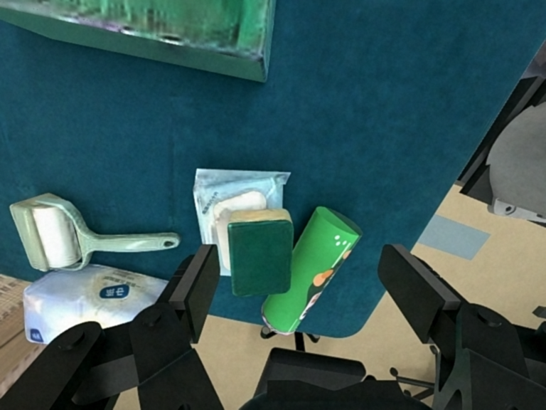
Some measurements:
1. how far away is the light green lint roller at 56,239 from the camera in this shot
28.5 cm.
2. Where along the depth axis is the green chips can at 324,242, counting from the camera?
25.4 cm.
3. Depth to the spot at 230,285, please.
36.5 cm.
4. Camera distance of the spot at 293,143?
27.2 cm.
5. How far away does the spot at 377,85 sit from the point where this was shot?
24.6 cm.
